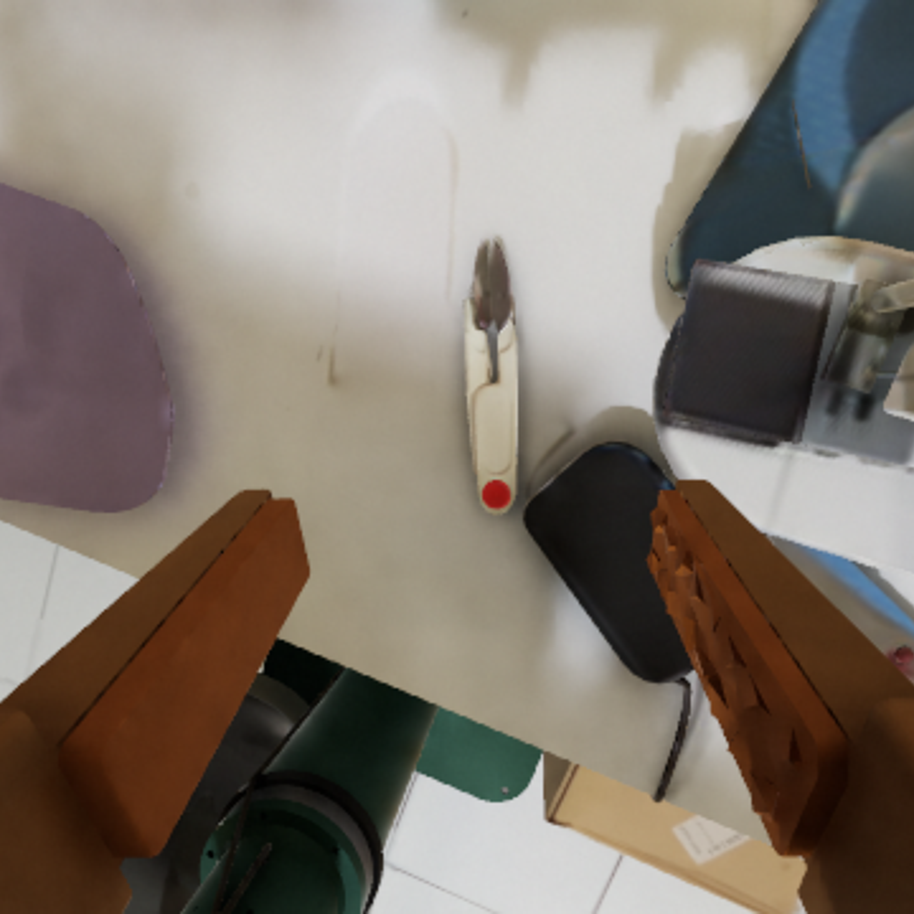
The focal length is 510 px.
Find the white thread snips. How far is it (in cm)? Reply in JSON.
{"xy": [488, 443], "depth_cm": 21.5}
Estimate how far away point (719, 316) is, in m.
0.134
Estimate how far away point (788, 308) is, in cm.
13.1
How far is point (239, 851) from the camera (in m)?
0.373
